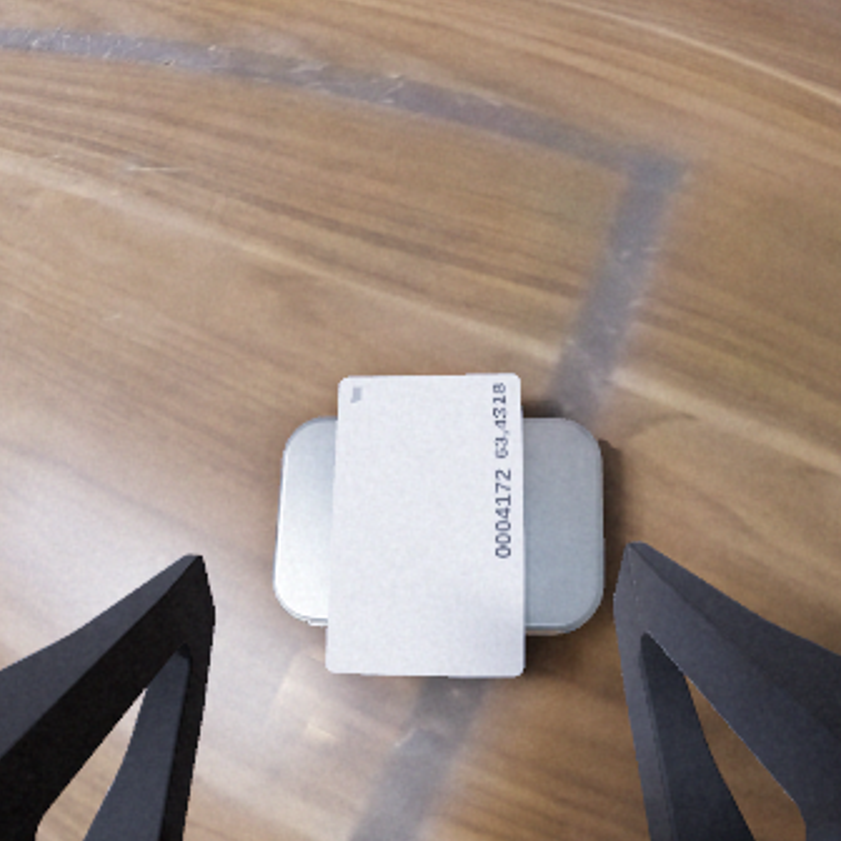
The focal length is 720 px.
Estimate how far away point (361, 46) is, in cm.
29.9
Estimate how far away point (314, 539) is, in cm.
20.3
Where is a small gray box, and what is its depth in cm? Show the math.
Location: (549, 466)
Edge pixels: (561, 418), (564, 632)
Apparent size = sqrt((564 - 561)**2 + (632 - 418)**2) = 214 px
Actual size ~ 6.2 cm
Depth = focal length * actual size / apparent size = 720 * 6.2 / 214 = 20.9 cm
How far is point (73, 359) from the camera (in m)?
0.261
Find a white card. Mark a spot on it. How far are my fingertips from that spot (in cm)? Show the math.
Where the fingertips would meet: pixel (412, 584), depth ~ 11.1 cm
White card: pixel (461, 524), depth ~ 19.7 cm
Forward = object depth - fingertip depth = 19.7 - 11.1 = 8.6 cm
Right of the fingertips ~ 1.5 cm
Down from the fingertips ~ 0.6 cm
Distance = sqrt(forward**2 + right**2 + down**2) = sqrt(8.6**2 + 1.5**2 + 0.6**2) = 8.8 cm
